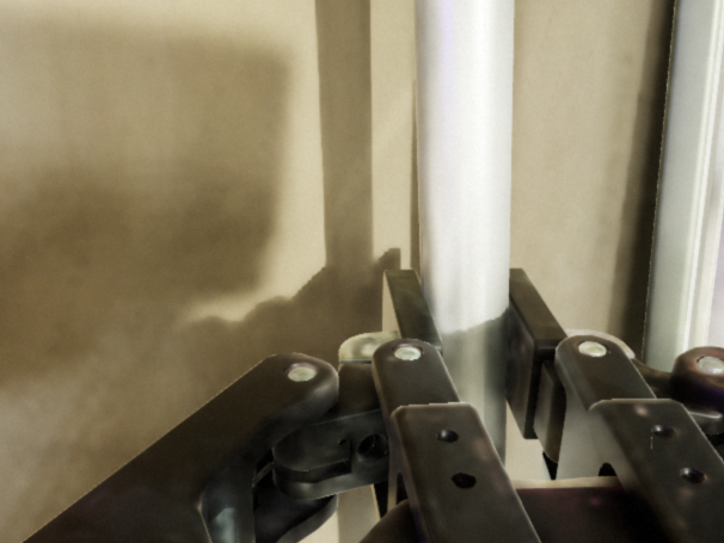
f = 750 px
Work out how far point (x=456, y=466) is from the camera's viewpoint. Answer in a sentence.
It's roughly 0.091 metres from the lens.
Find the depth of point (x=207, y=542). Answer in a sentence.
The depth is 0.085 metres.
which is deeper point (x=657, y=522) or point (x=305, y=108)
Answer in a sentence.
I think point (x=305, y=108).
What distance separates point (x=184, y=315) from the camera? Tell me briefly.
0.152 metres.
